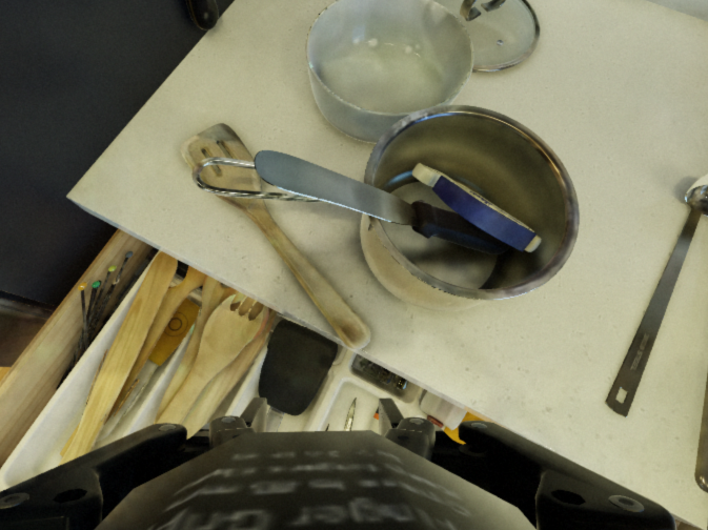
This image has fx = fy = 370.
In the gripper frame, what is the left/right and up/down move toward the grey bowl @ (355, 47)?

The in-plane displacement from the gripper axis to the grey bowl @ (355, 47) amounts to 0.038 metres to the right and 0.368 metres up.

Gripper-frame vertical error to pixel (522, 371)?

In the tool frame, the vertical correction needed to align with pixel (522, 371) is 0.015 metres down.

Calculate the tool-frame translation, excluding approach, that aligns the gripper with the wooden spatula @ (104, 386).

Go 0.266 metres to the left and 0.053 metres down.

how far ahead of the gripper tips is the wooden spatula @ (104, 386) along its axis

0.289 metres along the approach axis.

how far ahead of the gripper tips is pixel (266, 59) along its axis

0.256 metres along the approach axis.

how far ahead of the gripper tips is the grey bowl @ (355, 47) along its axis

0.253 metres along the approach axis.

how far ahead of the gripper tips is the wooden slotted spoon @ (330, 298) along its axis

0.182 metres along the approach axis.

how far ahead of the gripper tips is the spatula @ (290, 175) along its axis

0.056 metres along the approach axis.

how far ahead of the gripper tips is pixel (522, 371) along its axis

0.185 metres along the approach axis.

